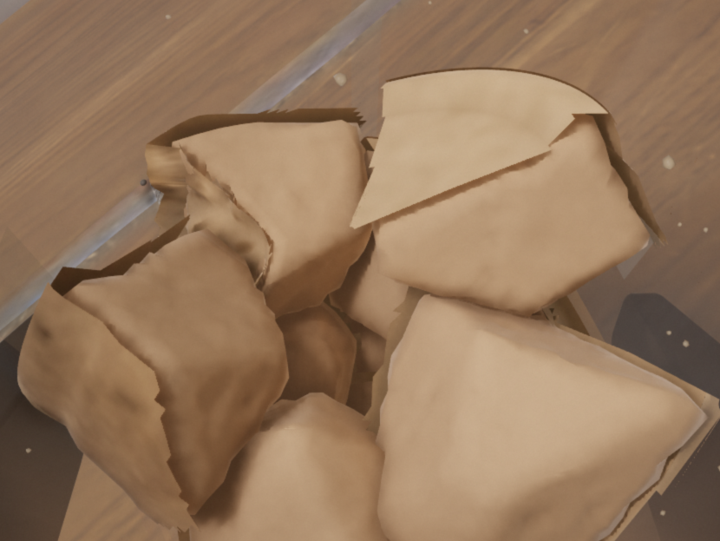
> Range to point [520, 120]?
83 mm
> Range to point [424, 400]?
80 mm
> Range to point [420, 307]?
88 mm
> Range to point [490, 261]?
85 mm
